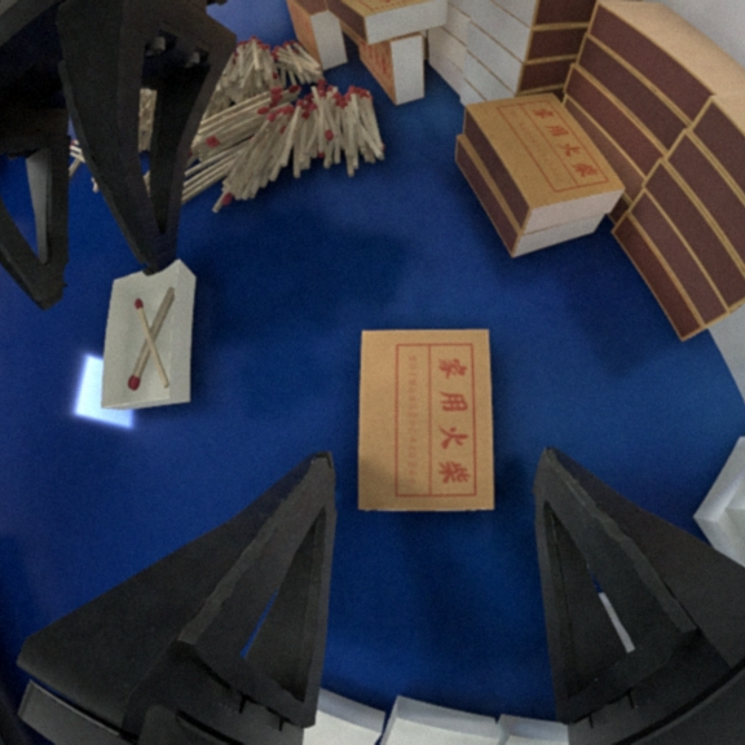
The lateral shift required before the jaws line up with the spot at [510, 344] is 0.025 meters right.
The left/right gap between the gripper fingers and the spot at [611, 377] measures 0.060 meters right.
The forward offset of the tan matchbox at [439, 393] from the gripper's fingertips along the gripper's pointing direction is 0.017 meters.
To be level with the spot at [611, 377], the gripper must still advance 0.033 meters.
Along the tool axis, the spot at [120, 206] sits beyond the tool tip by 0.014 meters.
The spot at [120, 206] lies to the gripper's left.
